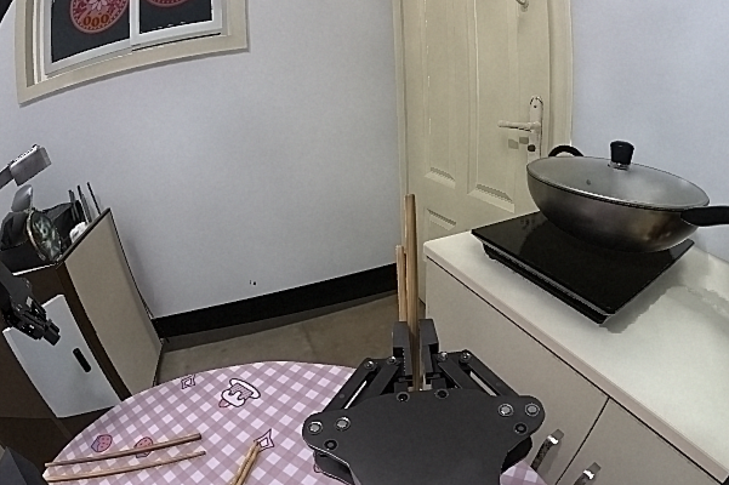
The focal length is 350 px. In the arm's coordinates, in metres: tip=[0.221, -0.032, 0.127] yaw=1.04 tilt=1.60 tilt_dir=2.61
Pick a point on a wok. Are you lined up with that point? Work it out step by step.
Wok: pixel (671, 227)
Going straight down, the gripper lands at: (411, 422)
Gap right in the picture ≈ 0.365 m
Gap up in the picture ≈ 0.177 m
Picture right, in the arm's axes = (cos(yaw), sin(yaw)) = (cos(1.04), sin(1.04)) = (0.506, 0.862)
Picture up, in the arm's axes = (-sin(yaw), cos(yaw)) = (-0.862, 0.506)
Move = gap right · picture right + gap up · picture up = 0.365 · (0.506, 0.862) + 0.177 · (-0.862, 0.506) = (0.032, 0.404) m
Goal = tip + move = (0.221, -0.032) + (0.032, 0.404) = (0.253, 0.372) m
Distance to move = √(0.032² + 0.404²) = 0.405 m
Lined up (within 0.02 m)? 0.405 ≥ 0.02, so no
